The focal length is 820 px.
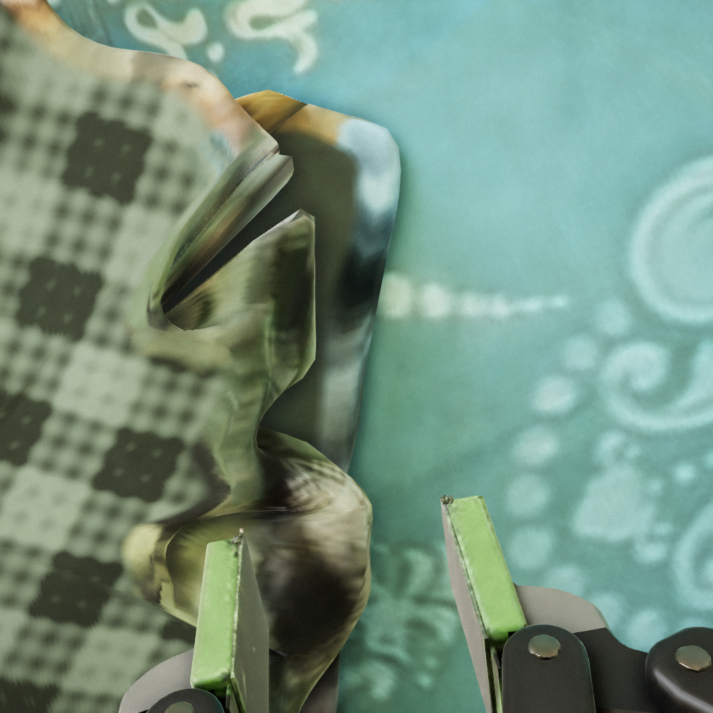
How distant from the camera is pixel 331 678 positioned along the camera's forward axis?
30.1 cm

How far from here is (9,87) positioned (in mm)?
252

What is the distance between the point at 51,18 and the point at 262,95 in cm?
6.7

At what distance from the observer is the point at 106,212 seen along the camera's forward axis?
0.249 m

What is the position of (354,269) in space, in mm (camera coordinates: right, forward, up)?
(-1, 293, 31)

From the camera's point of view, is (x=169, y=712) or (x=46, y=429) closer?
(x=169, y=712)

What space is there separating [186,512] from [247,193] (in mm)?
101

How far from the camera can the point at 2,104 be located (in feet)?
0.827

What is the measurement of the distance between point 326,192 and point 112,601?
0.499 feet

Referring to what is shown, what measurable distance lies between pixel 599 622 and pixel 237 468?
15.1 cm

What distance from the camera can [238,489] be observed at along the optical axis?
0.257 metres

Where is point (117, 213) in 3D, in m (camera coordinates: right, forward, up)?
(-0.072, 0.249, 0.043)

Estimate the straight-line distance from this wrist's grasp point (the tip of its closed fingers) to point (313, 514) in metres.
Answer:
0.109

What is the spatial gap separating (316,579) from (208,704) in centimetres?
15.5

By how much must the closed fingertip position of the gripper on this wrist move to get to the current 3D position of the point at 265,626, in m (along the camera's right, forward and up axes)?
(-0.016, -0.002, -0.013)

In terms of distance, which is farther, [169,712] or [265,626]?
[265,626]

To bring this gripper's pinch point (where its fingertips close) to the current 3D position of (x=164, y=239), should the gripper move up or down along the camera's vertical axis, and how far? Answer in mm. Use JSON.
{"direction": "up", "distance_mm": 75}

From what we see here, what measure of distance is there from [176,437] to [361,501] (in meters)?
0.067

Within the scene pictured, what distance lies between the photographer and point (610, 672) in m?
0.116

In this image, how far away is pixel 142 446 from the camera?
0.832 ft

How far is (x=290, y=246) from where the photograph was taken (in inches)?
10.16

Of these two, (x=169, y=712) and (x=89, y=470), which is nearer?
(x=169, y=712)

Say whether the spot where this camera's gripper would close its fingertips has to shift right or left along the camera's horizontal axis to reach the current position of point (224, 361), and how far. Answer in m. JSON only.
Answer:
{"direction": "left", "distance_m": 0.039}

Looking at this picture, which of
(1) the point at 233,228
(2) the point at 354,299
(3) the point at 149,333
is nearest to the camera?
(3) the point at 149,333

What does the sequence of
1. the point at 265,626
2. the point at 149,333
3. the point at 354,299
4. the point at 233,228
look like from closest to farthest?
the point at 265,626 → the point at 149,333 → the point at 233,228 → the point at 354,299

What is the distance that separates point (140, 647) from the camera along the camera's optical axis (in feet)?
0.840

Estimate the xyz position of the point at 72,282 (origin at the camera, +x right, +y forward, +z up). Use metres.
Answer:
(-0.086, 0.251, 0.023)
